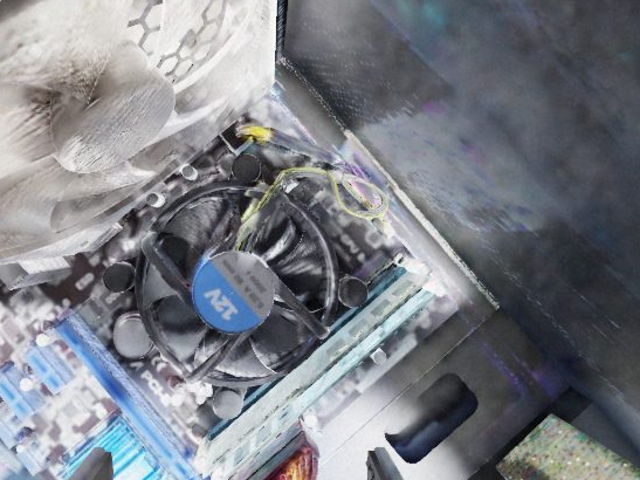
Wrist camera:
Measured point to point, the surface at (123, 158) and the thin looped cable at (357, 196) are 0.10 metres apart.
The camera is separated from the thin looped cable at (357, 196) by 0.17 metres.
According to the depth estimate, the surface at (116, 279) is 0.15 metres from the camera.
